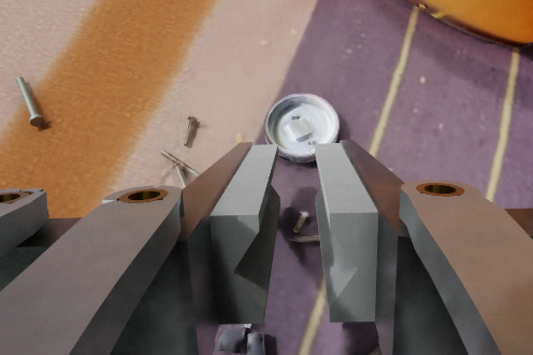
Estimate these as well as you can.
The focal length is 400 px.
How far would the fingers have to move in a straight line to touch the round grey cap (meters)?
Around 0.035 metres
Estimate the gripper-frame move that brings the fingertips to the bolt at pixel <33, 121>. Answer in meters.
Left: 0.099 metres; up: 0.013 metres; forward: 0.035 metres
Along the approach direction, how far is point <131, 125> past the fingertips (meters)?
Around 0.038 metres
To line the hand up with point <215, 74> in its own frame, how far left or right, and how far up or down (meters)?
Left: 0.033 metres; up: 0.029 metres
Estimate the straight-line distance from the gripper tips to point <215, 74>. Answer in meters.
Around 0.068 metres
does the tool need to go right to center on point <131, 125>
No
